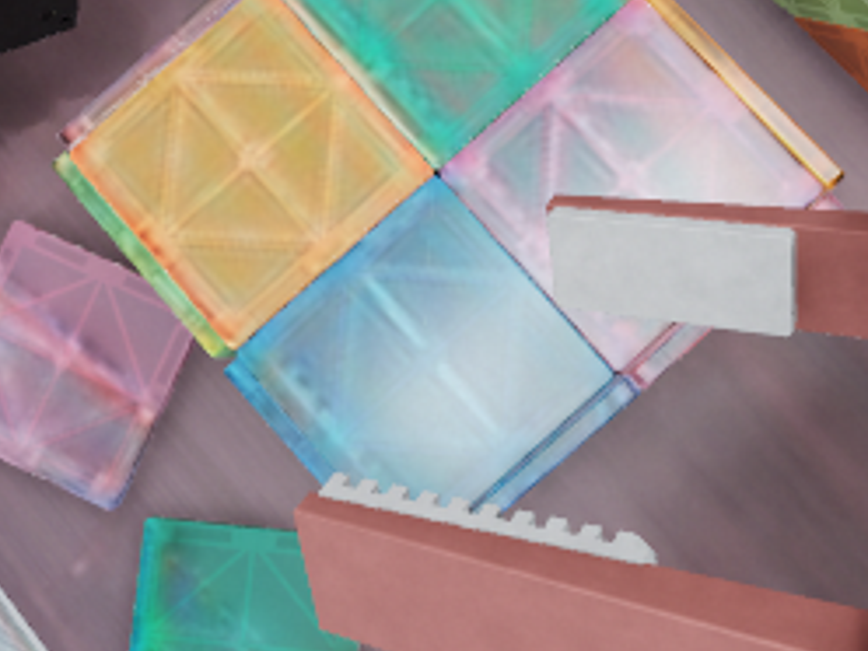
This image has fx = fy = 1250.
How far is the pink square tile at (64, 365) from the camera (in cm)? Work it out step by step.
Physical size ≈ 7.5 cm
Opposite edges: (17, 465), (114, 263)
Size in the image = √((114 − 17)² + (465 − 263)²) = 224 px
Depth = focal length × physical size / size in the image = 1250 × 7.5 / 224 = 41.9 cm
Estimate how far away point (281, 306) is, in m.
0.344
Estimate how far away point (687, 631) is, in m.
0.124
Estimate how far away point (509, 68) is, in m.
0.348
